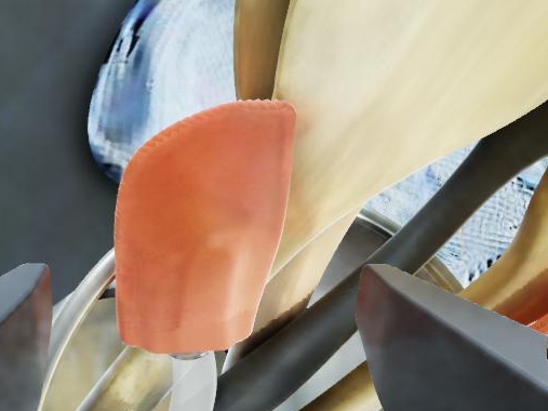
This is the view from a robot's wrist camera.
> Is the fingertip distance to the point at (120, 282) shorter than 5 cm? Yes or no?
Yes.
> According to the camera on the gripper, do we move up or down to point at the red orange spatula located at (187, 184)?
Up.
> Is the separation between the point at (492, 231) and the tool tip below 13 cm? Yes or no?
No.
> Compute the depth of the point at (444, 115) in camera coordinates. Round it.
Approximately 12 cm.
> How far must the arm move sideways so the gripper is aligned with the point at (444, 115)? Round it.
Right by 5 cm.
